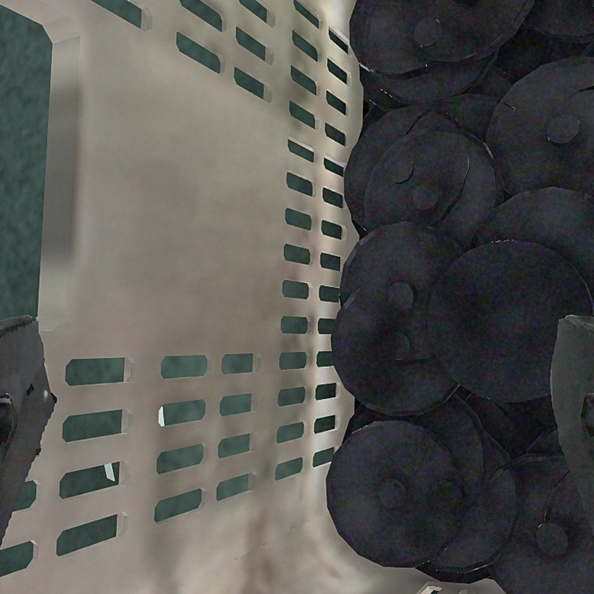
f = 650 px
I need the approach-axis distance from the fingertips to the black disc at (x=520, y=297).
(1) 6 inches (2) 4 inches (3) 10 inches (4) 2 inches
Answer: 1
What lateral offset do the fingertips have to make up to be aligned with the black disc at (x=520, y=297)?
(1) left: 4 inches (2) right: 4 inches
Answer: 2
Relative move from jaws to the spot at (x=534, y=93)?
(1) left: 4 inches, up: 0 inches, forward: 8 inches (2) right: 4 inches, up: 0 inches, forward: 8 inches
Answer: 2
